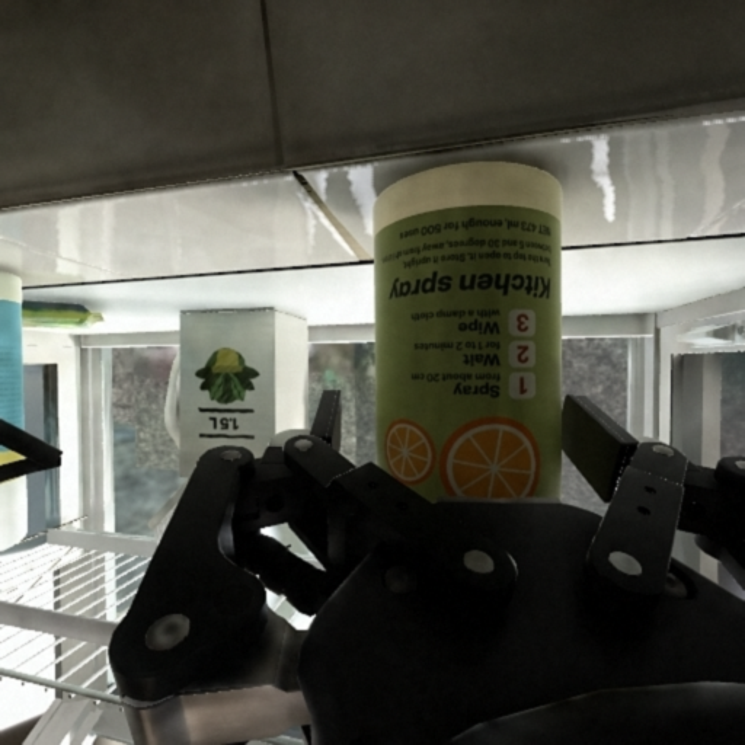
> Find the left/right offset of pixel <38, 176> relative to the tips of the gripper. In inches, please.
left: 6 in
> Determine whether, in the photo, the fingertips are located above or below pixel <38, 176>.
below
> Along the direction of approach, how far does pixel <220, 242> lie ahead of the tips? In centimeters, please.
approx. 6 cm
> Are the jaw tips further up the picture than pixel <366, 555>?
yes
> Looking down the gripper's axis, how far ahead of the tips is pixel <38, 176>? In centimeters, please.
approx. 2 cm
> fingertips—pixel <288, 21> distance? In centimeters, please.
approx. 14 cm
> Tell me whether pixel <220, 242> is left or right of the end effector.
left
